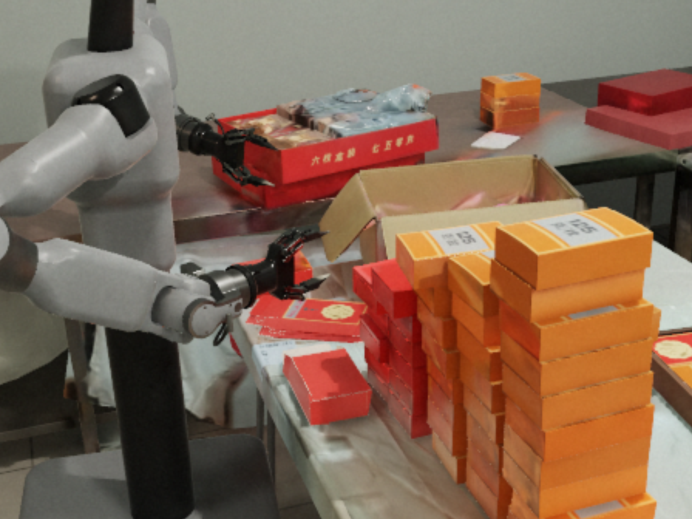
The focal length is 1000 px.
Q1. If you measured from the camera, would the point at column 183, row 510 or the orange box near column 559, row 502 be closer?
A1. The orange box near column 559, row 502

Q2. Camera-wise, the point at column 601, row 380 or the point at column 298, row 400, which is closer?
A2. The point at column 601, row 380

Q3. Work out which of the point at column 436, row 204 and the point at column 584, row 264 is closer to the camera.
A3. The point at column 584, row 264

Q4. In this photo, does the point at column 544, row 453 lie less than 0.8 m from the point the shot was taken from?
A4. Nope

